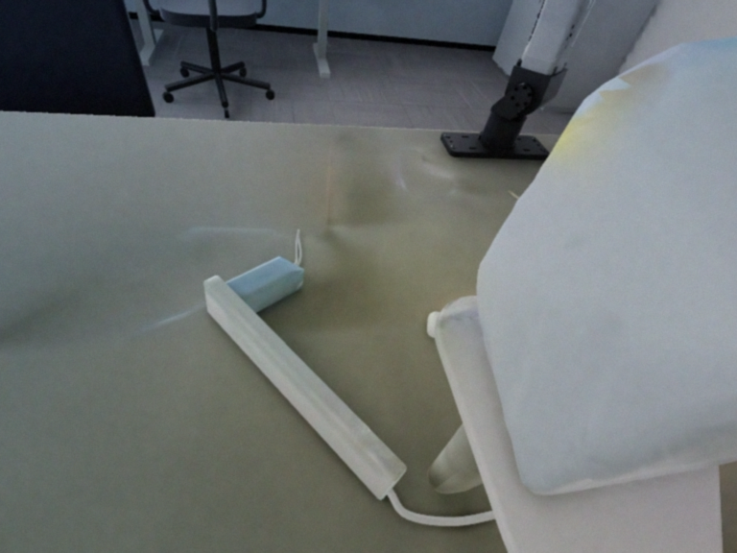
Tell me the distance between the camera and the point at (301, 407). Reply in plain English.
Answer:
The camera is separated from the point at (301, 407) by 32.1 centimetres.
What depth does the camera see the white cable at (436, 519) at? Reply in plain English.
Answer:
The distance from the camera to the white cable at (436, 519) is 28.4 centimetres.
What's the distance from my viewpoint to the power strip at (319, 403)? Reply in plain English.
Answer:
Looking through the camera, the power strip at (319, 403) is about 29.4 centimetres away.
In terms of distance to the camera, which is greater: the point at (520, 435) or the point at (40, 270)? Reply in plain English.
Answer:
Of the point at (520, 435) and the point at (40, 270), the more remote from the camera is the point at (40, 270).
